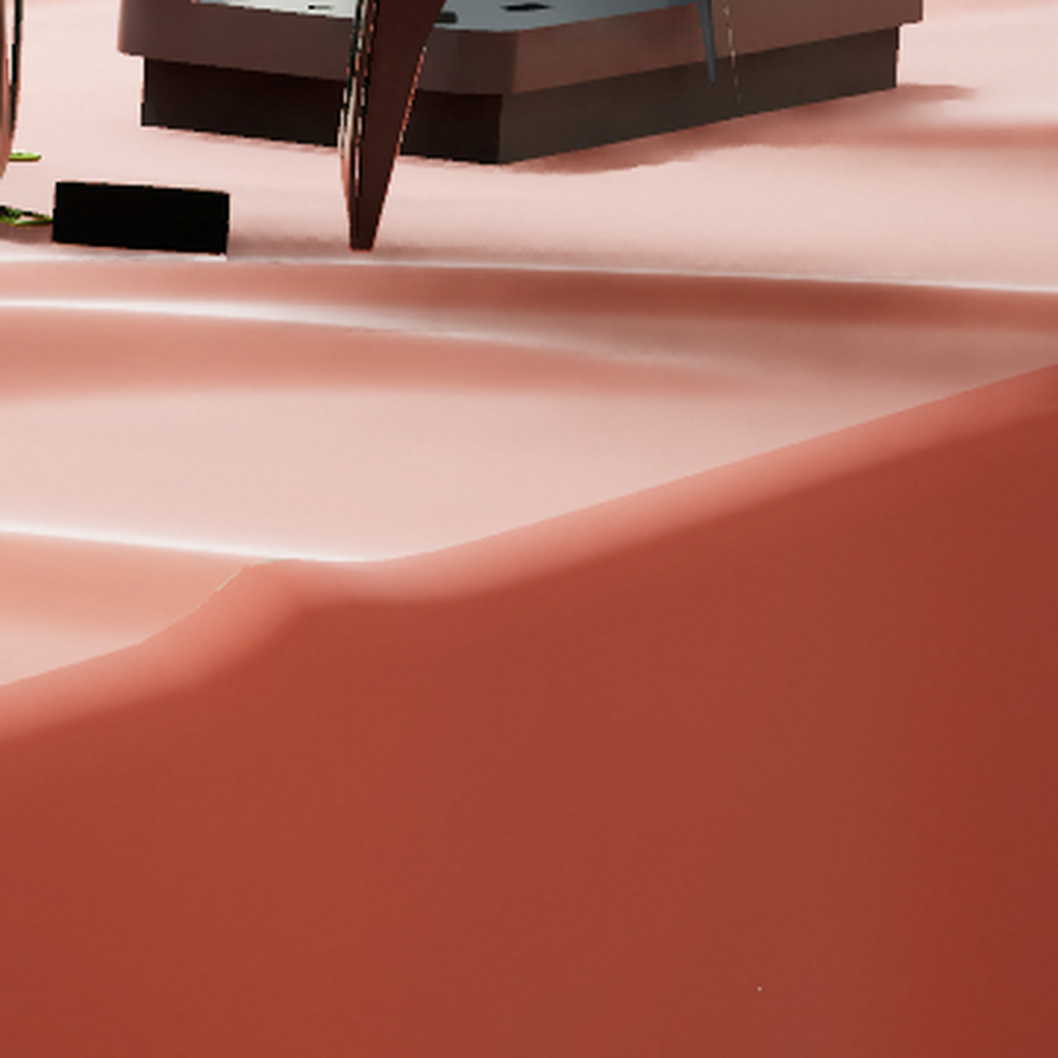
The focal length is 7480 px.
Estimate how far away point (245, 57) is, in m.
1.188
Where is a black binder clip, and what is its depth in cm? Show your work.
Pixel: (189, 216)
Endpoints: (52, 212), (228, 223)
Size in the image = √((228 - 52)² + (223 - 212)²) = 176 px
Actual size ≈ 2.5 cm
Depth = focal length × actual size / size in the image = 7480 × 2.5 / 176 = 106.2 cm
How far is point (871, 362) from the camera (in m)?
0.981
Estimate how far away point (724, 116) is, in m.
1.267
